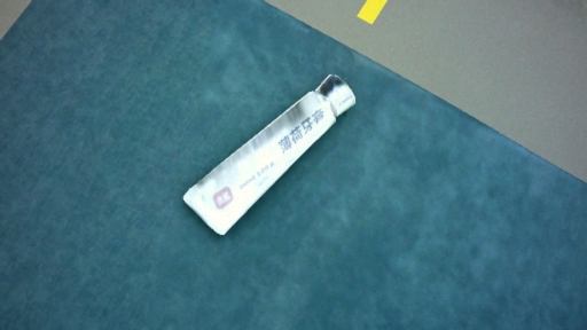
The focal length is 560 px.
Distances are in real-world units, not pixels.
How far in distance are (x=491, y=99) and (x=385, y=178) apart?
967 mm

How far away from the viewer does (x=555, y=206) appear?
53.9 cm

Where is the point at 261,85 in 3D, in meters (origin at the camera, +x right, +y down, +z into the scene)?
(-0.031, -0.078, 0.544)

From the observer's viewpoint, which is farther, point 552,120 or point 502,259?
point 552,120

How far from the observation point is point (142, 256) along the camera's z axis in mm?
491

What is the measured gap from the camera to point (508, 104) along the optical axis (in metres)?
1.391

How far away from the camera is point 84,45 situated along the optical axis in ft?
1.764

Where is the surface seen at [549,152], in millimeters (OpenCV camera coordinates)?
(629, -30, 1367)

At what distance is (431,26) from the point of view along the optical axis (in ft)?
4.688

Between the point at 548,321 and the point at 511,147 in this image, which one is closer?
the point at 548,321

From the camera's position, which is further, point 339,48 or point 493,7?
point 493,7

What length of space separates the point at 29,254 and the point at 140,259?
3.72 inches

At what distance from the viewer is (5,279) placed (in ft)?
1.559

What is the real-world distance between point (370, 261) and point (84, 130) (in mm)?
291

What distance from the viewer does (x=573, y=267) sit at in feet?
1.721

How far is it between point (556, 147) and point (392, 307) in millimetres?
1051

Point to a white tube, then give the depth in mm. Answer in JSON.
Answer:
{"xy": [288, 131], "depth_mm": 500}

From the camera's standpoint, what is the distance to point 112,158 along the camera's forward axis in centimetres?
51.1
